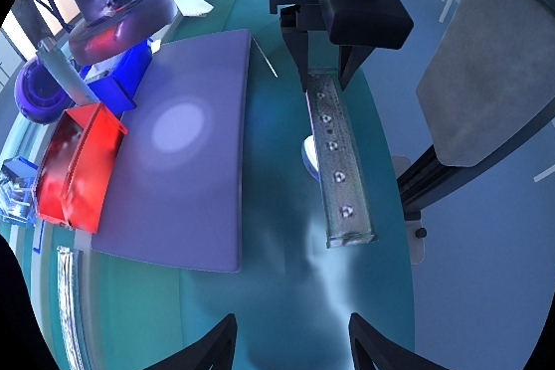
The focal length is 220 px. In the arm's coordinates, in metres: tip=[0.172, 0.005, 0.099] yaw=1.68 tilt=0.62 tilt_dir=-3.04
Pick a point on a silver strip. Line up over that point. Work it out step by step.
Silver strip: at (69, 278)
Where the gripper would land: (291, 297)
Error right in the image ≈ -0.272 m
Error up in the image ≈ -0.025 m, ignoring height (the point only appears above the landing spot because of the viewpoint)
Image right, in the arm's axes = (cos(yaw), sin(yaw)) = (cos(1.68), sin(1.68)) = (-0.109, 0.994)
Image up, in the arm's axes = (-sin(yaw), cos(yaw)) = (-0.994, -0.109)
Move = error right × image right + error up × image up = -0.272 × (-0.109, 0.994) + (-0.025) × (-0.994, -0.109) = (0.054, -0.268) m
New position = tip + move = (0.172, 0.005) + (0.054, -0.268) = (0.226, -0.263) m
Distance to move = √(0.054² + (-0.268)²) = 0.273 m
Lined up before moving (within 0.02 m)? 0.273 ≥ 0.02, so no
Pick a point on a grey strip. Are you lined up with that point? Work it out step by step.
Grey strip: at (344, 188)
Where the gripper would land: (291, 297)
Error right in the image ≈ 0.041 m
Error up in the image ≈ 0.094 m
Image right, in the arm's axes = (cos(yaw), sin(yaw)) = (cos(1.68), sin(1.68)) = (-0.109, 0.994)
Image up, in the arm's axes = (-sin(yaw), cos(yaw)) = (-0.994, -0.109)
Move = error right × image right + error up × image up = 0.041 × (-0.109, 0.994) + 0.094 × (-0.994, -0.109) = (-0.098, 0.031) m
New position = tip + move = (0.172, 0.005) + (-0.098, 0.031) = (0.074, 0.036) m
Distance to move = √((-0.098)² + 0.031²) = 0.103 m
Lined up (within 0.02 m)? 0.103 ≥ 0.02, so no
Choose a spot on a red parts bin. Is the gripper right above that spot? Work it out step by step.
Red parts bin: at (100, 133)
Where the gripper would land: (291, 297)
Error right in the image ≈ -0.247 m
Error up in the image ≈ 0.164 m
Image right, in the arm's axes = (cos(yaw), sin(yaw)) = (cos(1.68), sin(1.68)) = (-0.109, 0.994)
Image up, in the arm's axes = (-sin(yaw), cos(yaw)) = (-0.994, -0.109)
Move = error right × image right + error up × image up = -0.247 × (-0.109, 0.994) + 0.164 × (-0.994, -0.109) = (-0.136, -0.263) m
New position = tip + move = (0.172, 0.005) + (-0.136, -0.263) = (0.036, -0.258) m
Distance to move = √((-0.136)² + (-0.263)²) = 0.296 m
Lined up (within 0.02 m)? 0.296 ≥ 0.02, so no
